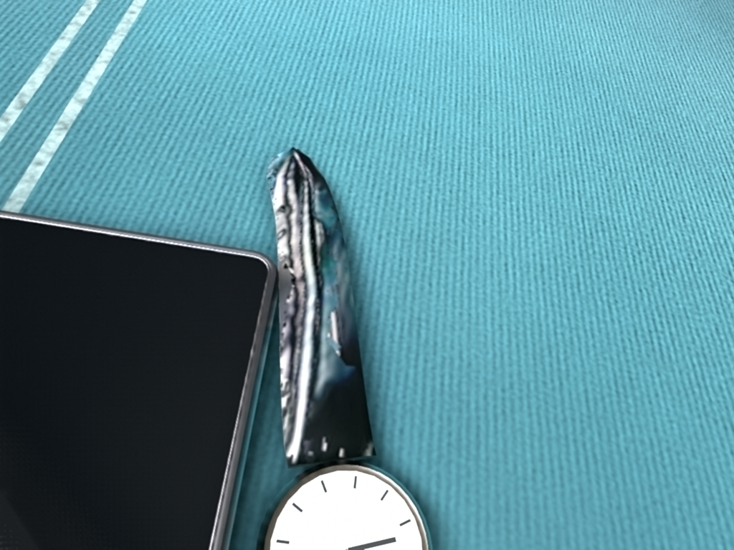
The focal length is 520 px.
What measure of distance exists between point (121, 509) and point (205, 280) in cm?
5.0

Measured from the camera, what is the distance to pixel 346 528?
9.9 cm

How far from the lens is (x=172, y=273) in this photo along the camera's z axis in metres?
0.122

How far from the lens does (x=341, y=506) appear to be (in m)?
0.101

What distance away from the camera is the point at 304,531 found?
9.8cm

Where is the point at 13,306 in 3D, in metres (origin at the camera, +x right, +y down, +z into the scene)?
(-0.075, 0.007, 0.111)

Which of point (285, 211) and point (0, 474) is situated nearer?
point (0, 474)

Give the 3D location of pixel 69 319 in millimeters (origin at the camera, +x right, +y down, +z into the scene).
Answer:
(-64, 10, 111)

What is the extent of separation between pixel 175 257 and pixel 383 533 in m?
0.077

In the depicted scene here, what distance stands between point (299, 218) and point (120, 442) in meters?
0.070

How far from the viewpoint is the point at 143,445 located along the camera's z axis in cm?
10.0

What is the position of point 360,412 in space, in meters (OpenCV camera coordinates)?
(-0.001, 0.030, 0.114)

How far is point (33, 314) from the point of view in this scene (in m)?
0.111

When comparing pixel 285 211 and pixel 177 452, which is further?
pixel 285 211

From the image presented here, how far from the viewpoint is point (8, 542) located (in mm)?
88

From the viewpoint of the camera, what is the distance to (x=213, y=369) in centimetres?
11.1

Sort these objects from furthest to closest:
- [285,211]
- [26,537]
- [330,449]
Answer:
1. [285,211]
2. [330,449]
3. [26,537]

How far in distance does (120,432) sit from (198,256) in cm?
4.4

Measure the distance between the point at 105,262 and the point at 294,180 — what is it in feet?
0.184

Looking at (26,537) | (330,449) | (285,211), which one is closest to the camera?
(26,537)

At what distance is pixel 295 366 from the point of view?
4.57 inches

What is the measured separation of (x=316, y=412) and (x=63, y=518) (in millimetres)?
49

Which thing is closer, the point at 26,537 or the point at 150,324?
the point at 26,537
